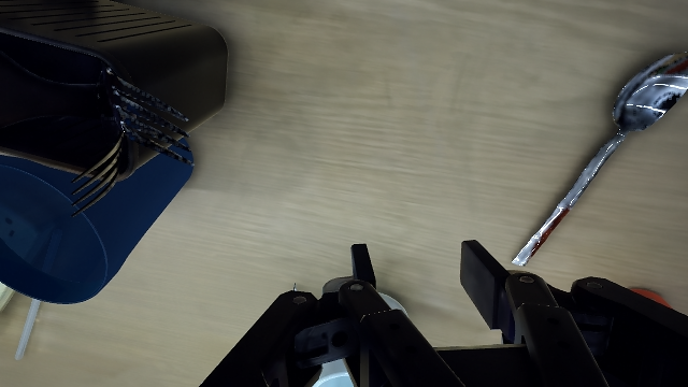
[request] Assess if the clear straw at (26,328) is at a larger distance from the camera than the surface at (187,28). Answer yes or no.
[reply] Yes.
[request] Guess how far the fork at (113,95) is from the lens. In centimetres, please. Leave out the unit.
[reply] 14.3
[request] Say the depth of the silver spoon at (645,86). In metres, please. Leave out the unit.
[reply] 0.228
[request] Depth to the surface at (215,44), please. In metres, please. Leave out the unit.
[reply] 0.232
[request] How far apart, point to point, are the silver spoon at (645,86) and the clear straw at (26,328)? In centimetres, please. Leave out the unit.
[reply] 60.0
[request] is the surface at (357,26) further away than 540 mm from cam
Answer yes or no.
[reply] No.
